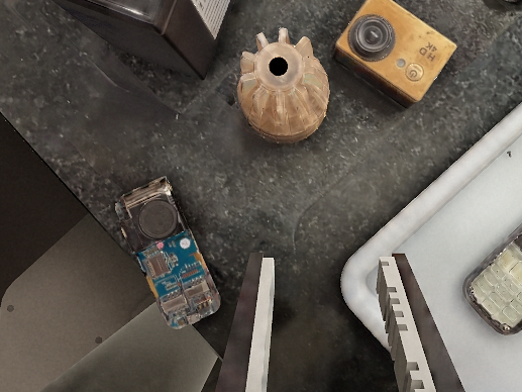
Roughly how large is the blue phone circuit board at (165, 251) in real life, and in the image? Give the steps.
Actual span ≈ 9.1 cm
Opposite edges: (137, 187), (197, 321)
Span in the image = sqrt((197 - 137)^2 + (321 - 187)^2) = 147 px
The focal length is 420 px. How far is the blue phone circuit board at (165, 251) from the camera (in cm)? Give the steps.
Depth = focal length * actual span / span in the image = 420 * 9.1 / 147 = 26.0 cm
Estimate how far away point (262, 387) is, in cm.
8.1
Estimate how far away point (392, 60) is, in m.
0.246
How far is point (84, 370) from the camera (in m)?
0.447
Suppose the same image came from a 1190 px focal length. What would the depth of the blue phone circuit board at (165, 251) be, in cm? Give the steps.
Depth = focal length * actual span / span in the image = 1190 * 9.1 / 147 = 73.7 cm
